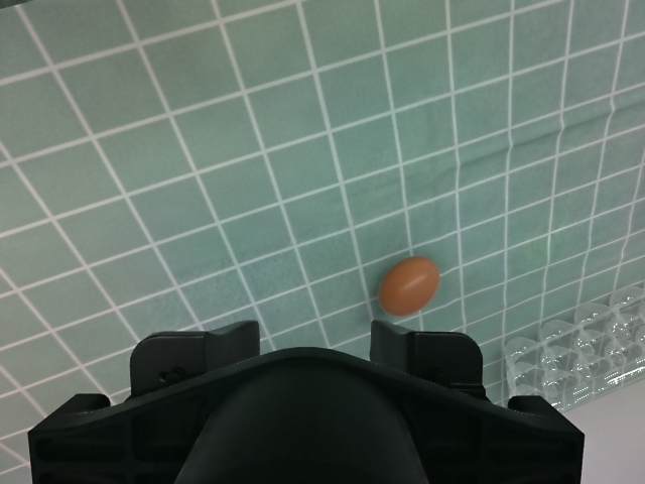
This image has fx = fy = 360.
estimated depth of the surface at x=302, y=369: 9cm.
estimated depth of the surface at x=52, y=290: 25cm.
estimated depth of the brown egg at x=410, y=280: 28cm.
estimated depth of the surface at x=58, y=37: 19cm.
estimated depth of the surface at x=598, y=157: 32cm.
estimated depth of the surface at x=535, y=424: 9cm.
